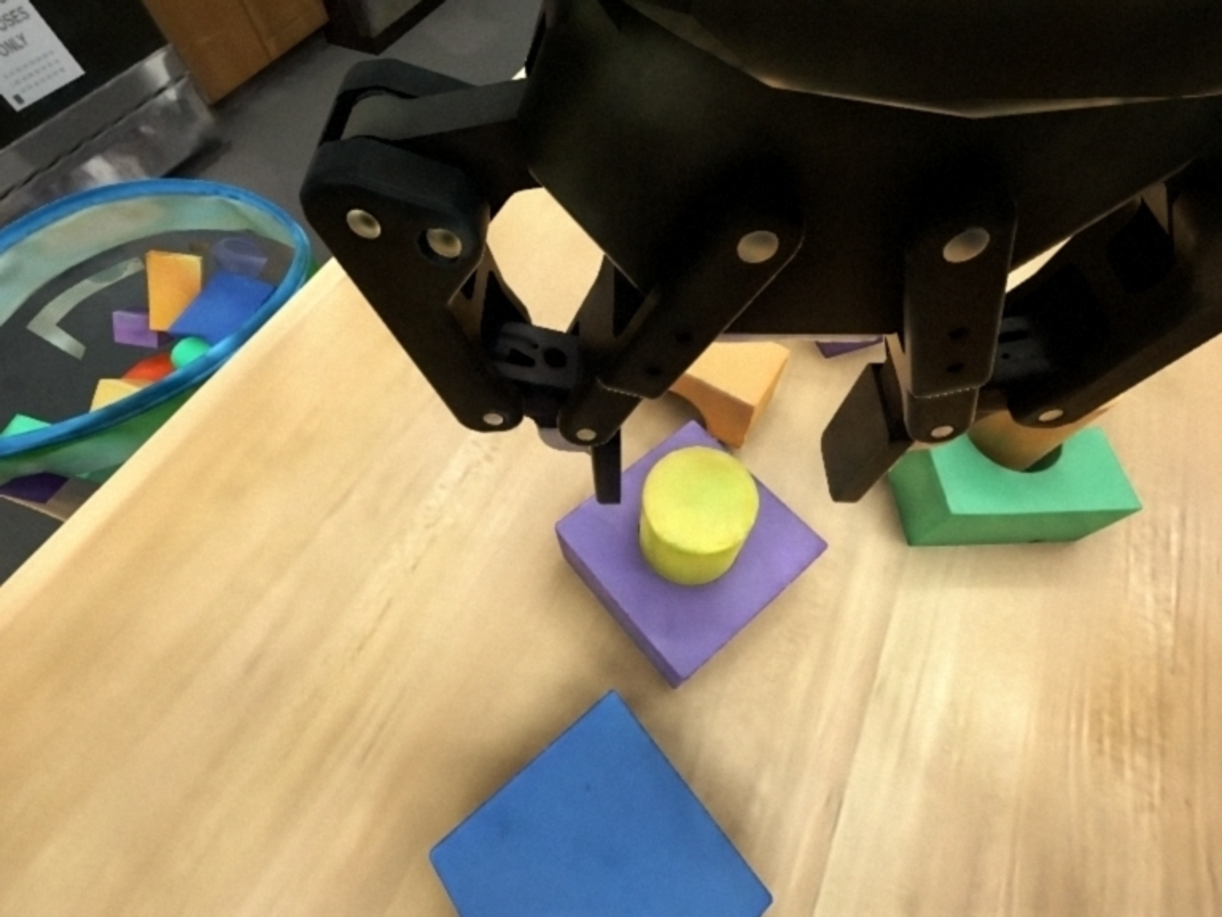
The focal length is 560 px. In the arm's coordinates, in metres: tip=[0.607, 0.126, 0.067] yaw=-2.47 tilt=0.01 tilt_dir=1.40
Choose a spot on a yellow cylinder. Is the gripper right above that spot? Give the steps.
Yellow cylinder: pixel (696, 537)
Going straight down, the gripper lands at: (712, 503)
Offset right in the image ≈ -0.006 m
Offset up in the image ≈ -0.011 m
Image right, in the arm's axes = (cos(yaw), sin(yaw)) = (cos(-2.47), sin(-2.47)) = (-0.783, -0.622)
Image up, in the arm's axes = (-sin(yaw), cos(yaw)) = (0.622, -0.783)
Move = offset right × image right + offset up × image up = -0.006 × (-0.783, -0.622) + (-0.011) × (0.622, -0.783) = (-0.002, 0.012) m
Target = tip + move = (0.607, 0.126) + (-0.002, 0.012) = (0.605, 0.138) m
Length of the move = √((-0.002)² + 0.012²) = 0.012 m
Lined up (within 0.02 m)? 0.012 < 0.02, so yes
